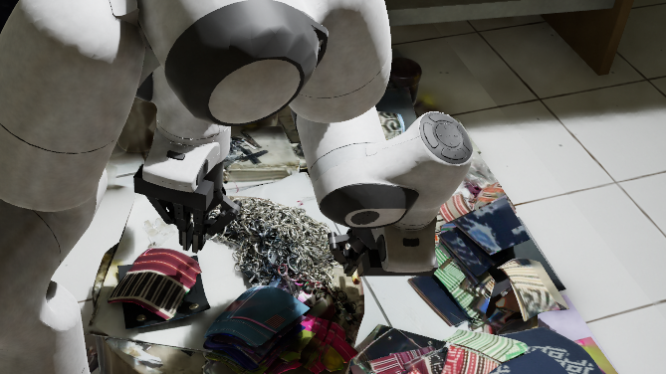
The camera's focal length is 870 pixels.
Answer this for the image: the point at [508, 239] closer to the camera than the point at [565, 51]? Write 1 for yes and 0 for no.

1

Which has the lower depth value, the point at [295, 371] or the point at [403, 85]?

The point at [295, 371].

The point at [243, 114] is how far from the point at [403, 85]?

132 centimeters.

The point at [645, 320] — depth?

154 centimeters.

